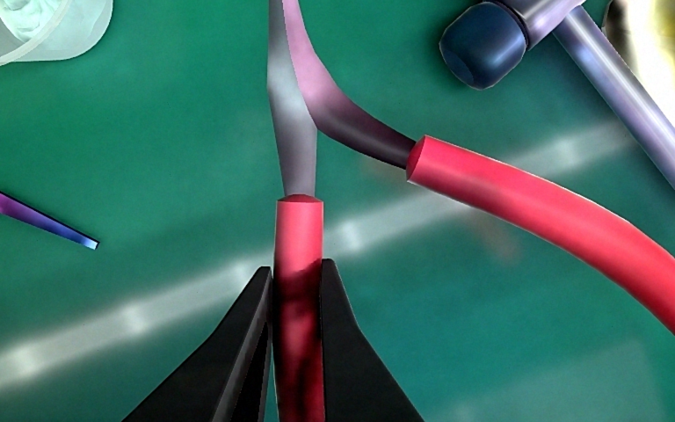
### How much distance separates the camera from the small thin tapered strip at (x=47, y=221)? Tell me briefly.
It's about 20.0 cm away.

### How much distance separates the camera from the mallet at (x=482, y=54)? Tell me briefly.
It's about 17.5 cm away.

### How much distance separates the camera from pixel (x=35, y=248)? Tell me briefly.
It's about 20.5 cm away.

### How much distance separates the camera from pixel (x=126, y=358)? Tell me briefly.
It's about 21.2 cm away.

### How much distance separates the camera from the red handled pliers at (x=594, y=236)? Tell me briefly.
It's about 12.7 cm away.

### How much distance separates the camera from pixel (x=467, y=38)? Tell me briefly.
It's about 17.6 cm away.

